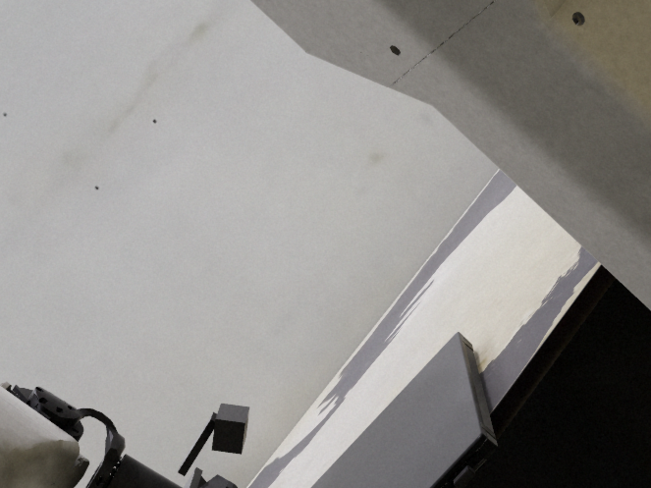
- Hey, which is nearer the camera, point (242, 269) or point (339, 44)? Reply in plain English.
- Point (339, 44), I think.
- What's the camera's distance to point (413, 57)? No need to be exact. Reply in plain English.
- Estimated at 4 feet.
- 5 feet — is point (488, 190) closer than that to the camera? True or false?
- false
